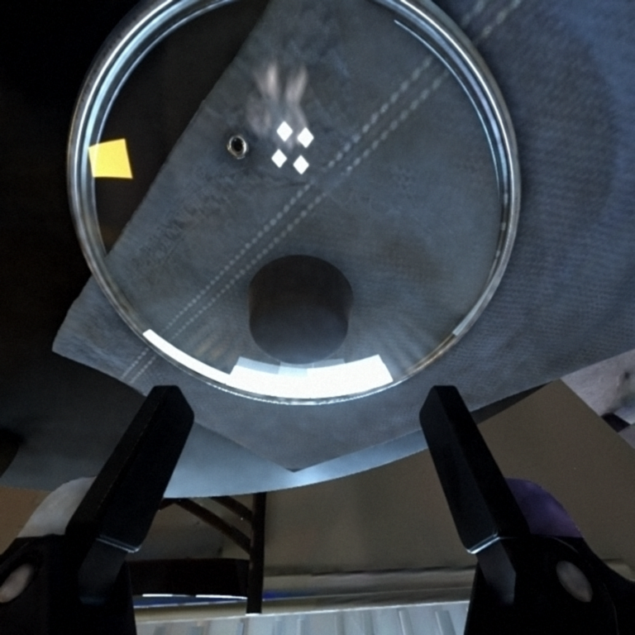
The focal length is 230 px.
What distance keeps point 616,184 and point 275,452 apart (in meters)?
0.391

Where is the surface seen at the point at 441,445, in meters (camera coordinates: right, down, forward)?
(0.038, 0.039, 0.072)

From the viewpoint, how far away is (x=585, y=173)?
12.9cm

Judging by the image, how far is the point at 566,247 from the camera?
154mm

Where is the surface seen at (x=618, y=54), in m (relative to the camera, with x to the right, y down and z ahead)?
(0.129, -0.112, 0.100)

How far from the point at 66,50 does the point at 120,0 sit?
0.107 feet

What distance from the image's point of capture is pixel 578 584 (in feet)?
0.134

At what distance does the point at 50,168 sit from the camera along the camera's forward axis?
126mm

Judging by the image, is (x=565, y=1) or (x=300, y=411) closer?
(x=565, y=1)

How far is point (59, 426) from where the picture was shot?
280 mm

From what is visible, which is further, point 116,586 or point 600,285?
point 600,285

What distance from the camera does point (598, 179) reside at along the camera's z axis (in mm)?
131

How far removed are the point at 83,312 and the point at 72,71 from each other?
13.9 cm

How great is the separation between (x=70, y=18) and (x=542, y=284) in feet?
0.955

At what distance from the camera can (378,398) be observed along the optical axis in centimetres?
24.9

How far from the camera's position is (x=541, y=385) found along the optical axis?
0.258 metres

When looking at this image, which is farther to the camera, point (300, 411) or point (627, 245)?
point (300, 411)
